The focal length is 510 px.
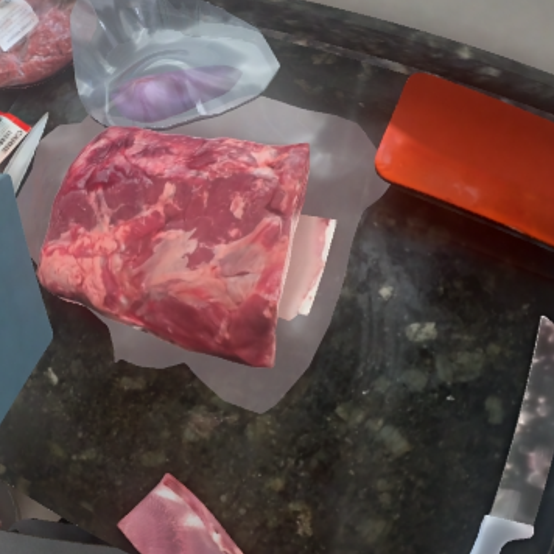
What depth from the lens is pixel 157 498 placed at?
44.4cm

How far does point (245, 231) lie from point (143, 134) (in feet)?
0.521

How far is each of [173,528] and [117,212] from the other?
299 mm

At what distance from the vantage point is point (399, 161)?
49.0 centimetres

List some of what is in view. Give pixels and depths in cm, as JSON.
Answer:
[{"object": "raw red meat slab", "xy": [151, 217], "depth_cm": 45.6}, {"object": "white handled kitchen knife", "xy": [531, 427], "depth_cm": 44.0}, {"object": "translucent plastic bag", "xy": [215, 59], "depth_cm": 54.5}]

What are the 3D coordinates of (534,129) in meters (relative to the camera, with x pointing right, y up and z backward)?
(0.279, 0.152, -0.491)

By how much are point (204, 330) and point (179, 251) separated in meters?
0.075

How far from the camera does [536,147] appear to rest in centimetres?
48.5

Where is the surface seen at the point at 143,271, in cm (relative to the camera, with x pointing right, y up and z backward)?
(-12.1, 0.4, -46.0)

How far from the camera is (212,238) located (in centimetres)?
44.7

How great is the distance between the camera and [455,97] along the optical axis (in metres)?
0.508

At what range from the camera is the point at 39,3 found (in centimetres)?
55.2

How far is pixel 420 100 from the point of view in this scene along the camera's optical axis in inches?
20.04

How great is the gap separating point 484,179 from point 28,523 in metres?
1.093

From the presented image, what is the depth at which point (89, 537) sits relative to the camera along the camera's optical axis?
0.943 metres
